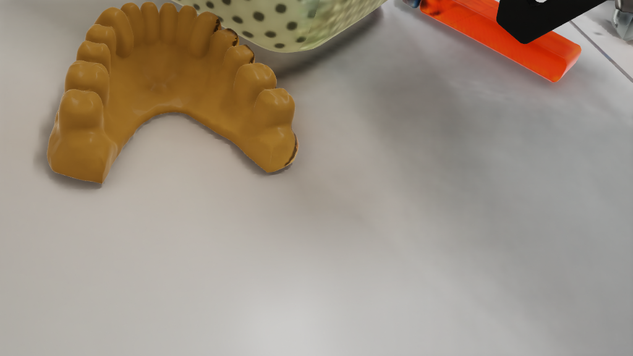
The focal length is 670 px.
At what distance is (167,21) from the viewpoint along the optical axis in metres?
0.188

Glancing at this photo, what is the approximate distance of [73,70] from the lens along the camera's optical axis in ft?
0.528

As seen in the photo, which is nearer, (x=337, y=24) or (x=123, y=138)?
(x=123, y=138)

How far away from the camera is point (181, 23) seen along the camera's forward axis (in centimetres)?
18.9

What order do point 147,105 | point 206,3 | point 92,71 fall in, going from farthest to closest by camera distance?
point 206,3
point 147,105
point 92,71

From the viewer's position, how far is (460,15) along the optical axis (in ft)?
0.865

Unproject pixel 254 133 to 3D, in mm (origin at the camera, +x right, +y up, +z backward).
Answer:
(-16, 12, -178)

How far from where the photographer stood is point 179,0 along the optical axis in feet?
0.712

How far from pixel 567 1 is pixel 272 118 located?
11.5 centimetres

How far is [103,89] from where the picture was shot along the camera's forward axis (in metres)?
0.163

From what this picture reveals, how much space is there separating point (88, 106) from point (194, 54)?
0.046m

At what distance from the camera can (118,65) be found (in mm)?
182

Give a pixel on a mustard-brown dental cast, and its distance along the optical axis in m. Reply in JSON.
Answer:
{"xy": [151, 54], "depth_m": 0.190}

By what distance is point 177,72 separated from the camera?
0.194 metres

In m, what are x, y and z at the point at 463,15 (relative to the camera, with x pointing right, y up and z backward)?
(0.058, 0.064, -0.263)

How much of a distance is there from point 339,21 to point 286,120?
5.0 cm
